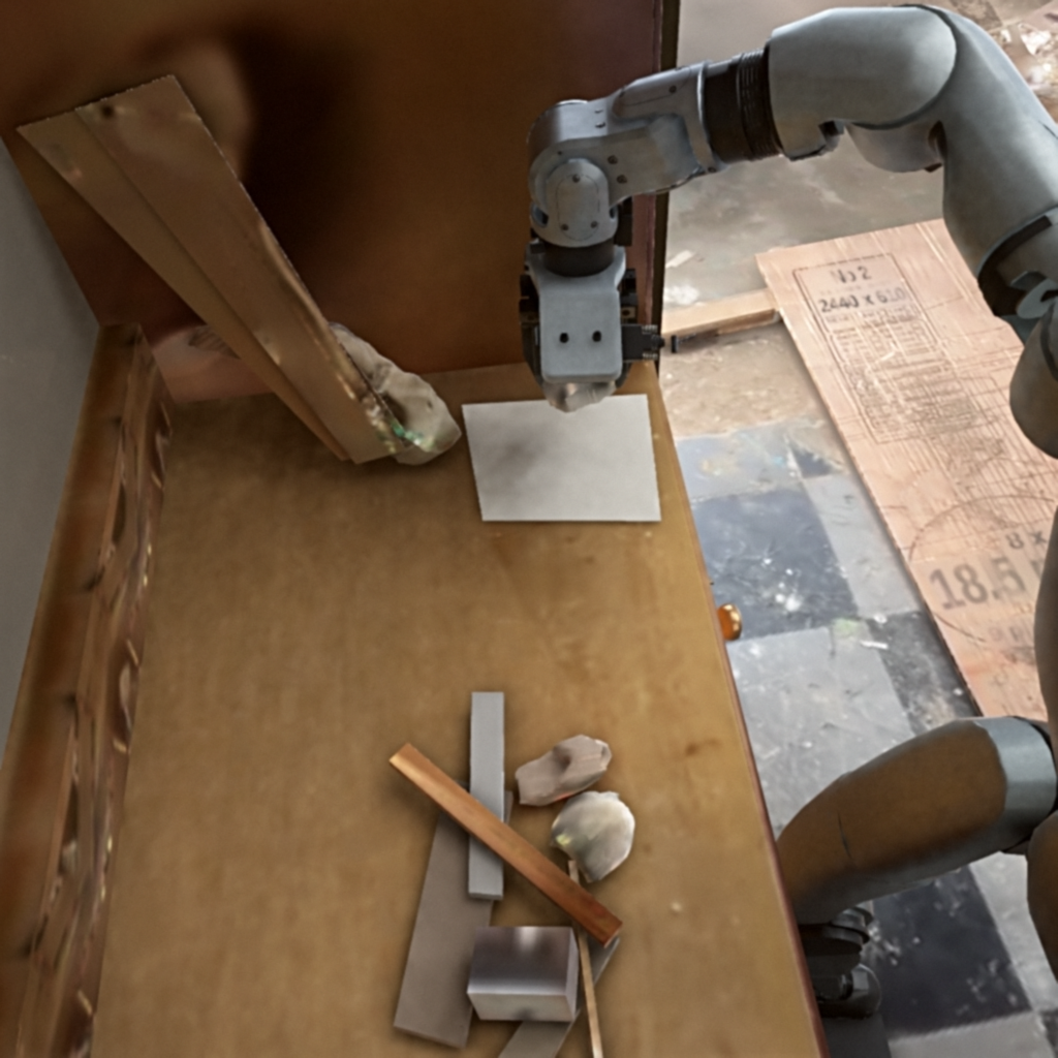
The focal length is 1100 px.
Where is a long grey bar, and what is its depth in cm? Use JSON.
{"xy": [487, 703], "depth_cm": 68.8}
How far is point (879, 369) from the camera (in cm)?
194.4
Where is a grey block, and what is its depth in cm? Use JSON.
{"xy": [524, 978], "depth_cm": 56.1}
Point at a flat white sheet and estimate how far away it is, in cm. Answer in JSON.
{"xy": [592, 457], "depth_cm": 82.7}
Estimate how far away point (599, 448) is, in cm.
83.2
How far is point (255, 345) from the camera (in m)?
0.77
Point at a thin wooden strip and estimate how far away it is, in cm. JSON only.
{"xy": [584, 911], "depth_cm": 59.8}
